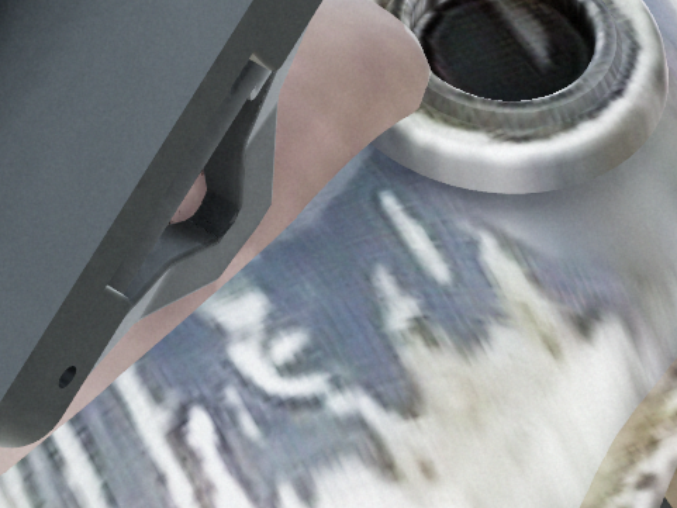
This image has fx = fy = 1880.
1. Is the spot at (192, 456) more distant from the camera than 43 cm?
No
2. Find the distance between the spot at (600, 490) and the camera. I need it in centimetres. Tell me briefly.
Estimated at 36.2 cm.
3. Distance between the spot at (427, 159) and the spot at (621, 420) please
I need it in centimetres. Tell me briefly.
About 7.1 cm apart.
4. Let me know whether the spot at (590, 0) is farther from the camera than 69 cm.
No
5. Tell me how far into the scene the spot at (427, 159) sits, measured from the camera. I need it in centimetres. Tell me briefly.
33.9 cm.
6. If I'm looking through this camera, how far away is the spot at (621, 420), in centimetres? Tell me briefly.
Looks like 37.0 cm.
7. How far is the spot at (201, 404) from me, looking through this camera, in centimetres? Answer in a sentence.
Its depth is about 31.8 cm.
8. camera to the spot at (317, 280) distance pls
I need it in centimetres. Tell me briefly.
32.7 cm from the camera.
